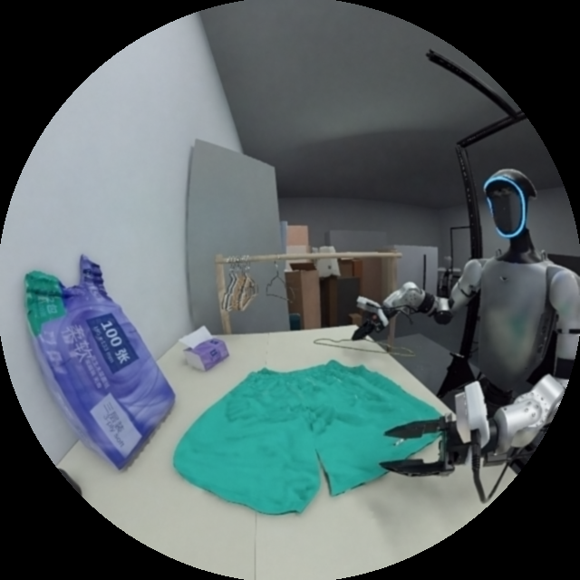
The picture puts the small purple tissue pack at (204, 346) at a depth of 56.6cm.
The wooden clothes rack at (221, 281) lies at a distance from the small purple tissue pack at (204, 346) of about 32.9cm.
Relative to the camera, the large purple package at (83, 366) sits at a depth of 18.3cm.
